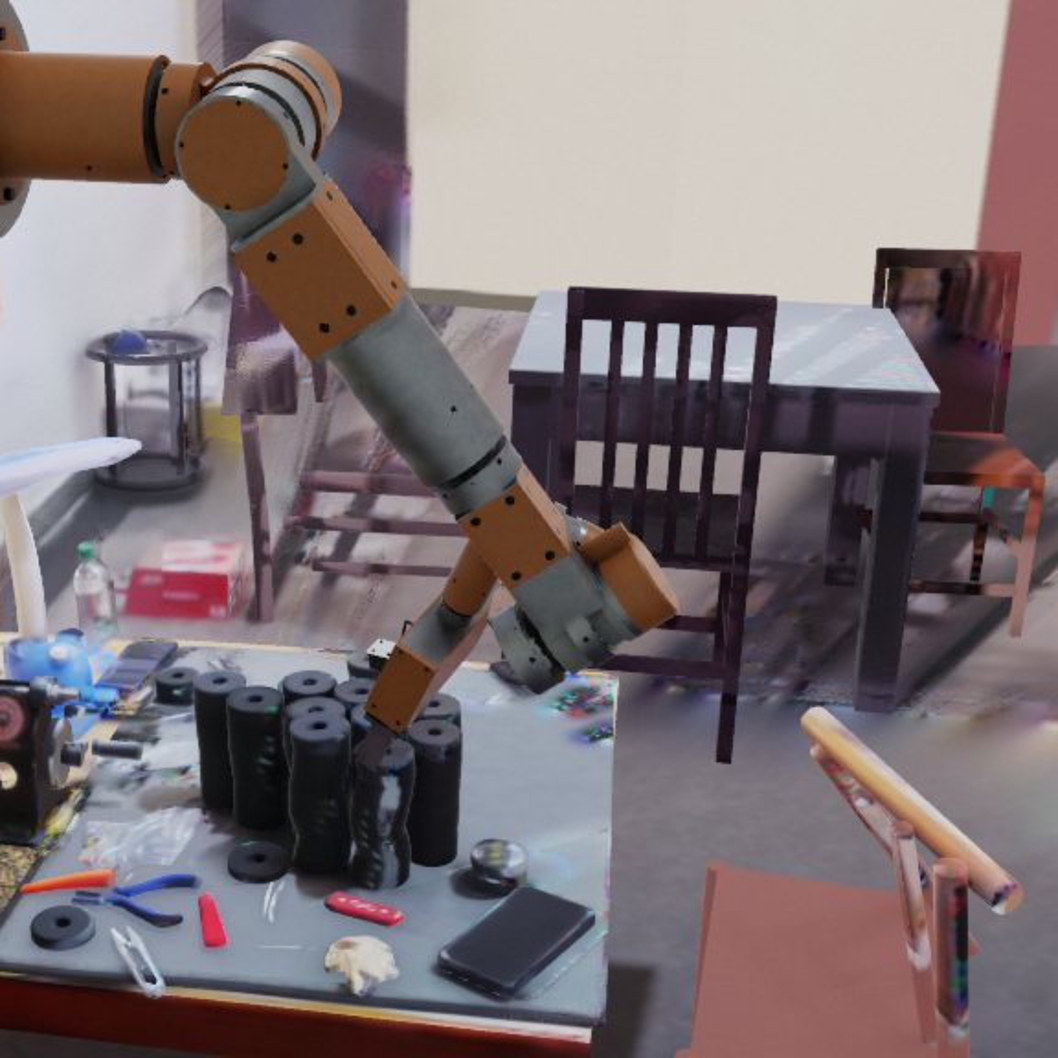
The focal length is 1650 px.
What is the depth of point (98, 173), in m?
1.066
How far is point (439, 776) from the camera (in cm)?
169.0
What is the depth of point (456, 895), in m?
1.685
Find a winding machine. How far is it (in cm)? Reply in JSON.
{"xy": [15, 735], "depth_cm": 177.2}
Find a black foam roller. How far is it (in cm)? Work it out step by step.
Pixel: (256, 809)
Opposite edges: (253, 685), (264, 830)
Size in pixels = √((264 - 253)² + (830 - 685)²) = 145 px
True size ≈ 15.8 cm
Distance = focal length · true size / size in pixels = 1650 · 15.8 / 145 = 179.8 cm
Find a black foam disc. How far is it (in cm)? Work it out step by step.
Pixel: (76, 932)
Opposite edges: (29, 927), (95, 927)
Size in pixels = 95 - 29 = 66 px
True size ≈ 6.4 cm
Distance = focal length · true size / size in pixels = 1650 · 6.4 / 66 = 160.0 cm
